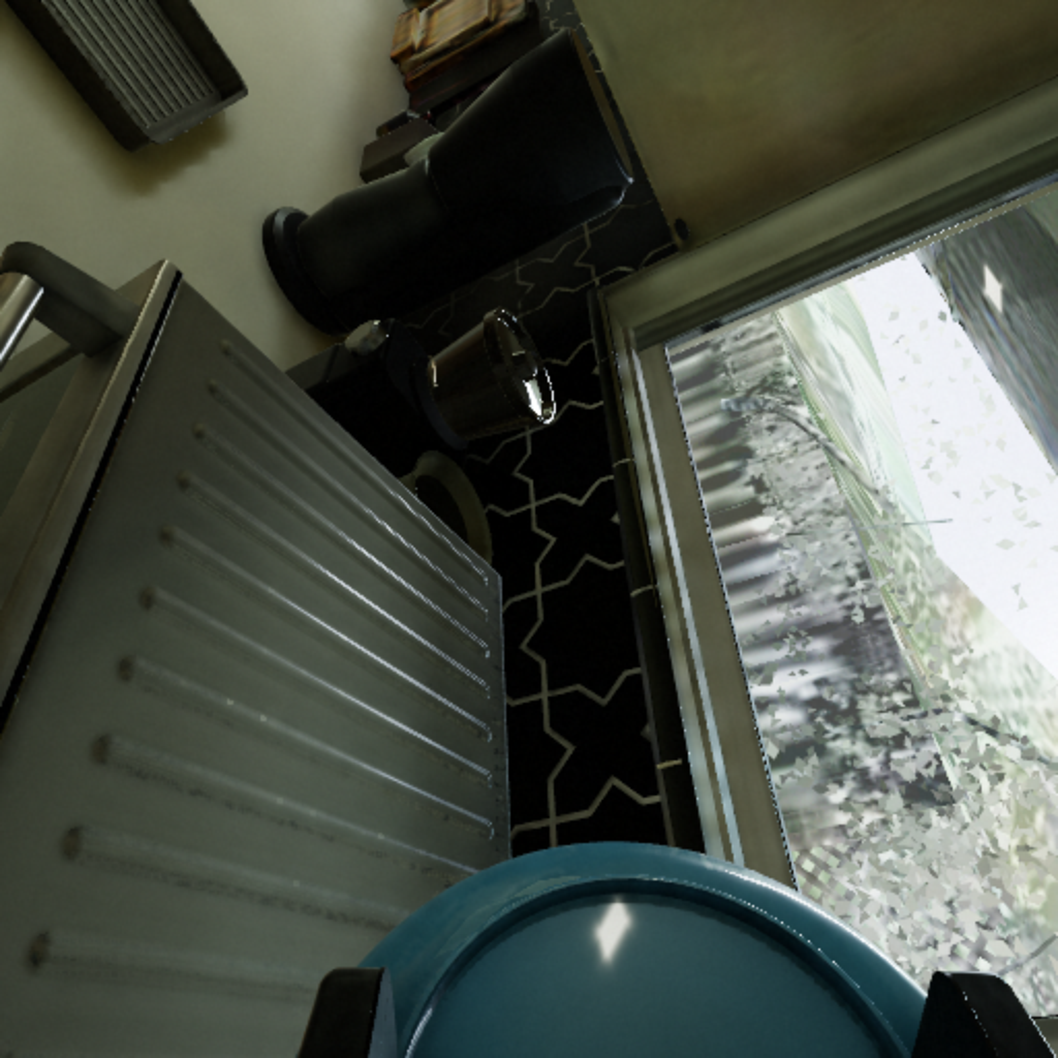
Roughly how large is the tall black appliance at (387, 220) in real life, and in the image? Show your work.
Real span ~ 18.7 cm
Edge pixels: (301, 261), (439, 197)
Span in the image = sqrt((439 - 301)**2 + (261 - 197)**2) = 152 px
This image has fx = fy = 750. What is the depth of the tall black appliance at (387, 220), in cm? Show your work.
Distance from the camera = focal length * real span / span in the image = 750 * 18.7 / 152 = 92.3 cm
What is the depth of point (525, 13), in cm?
144.3
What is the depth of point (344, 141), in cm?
120.1
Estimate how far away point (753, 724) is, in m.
0.616
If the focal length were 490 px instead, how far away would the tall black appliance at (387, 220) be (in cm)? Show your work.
Distance from the camera = focal length * real span / span in the image = 490 * 18.7 / 152 = 60.3 cm
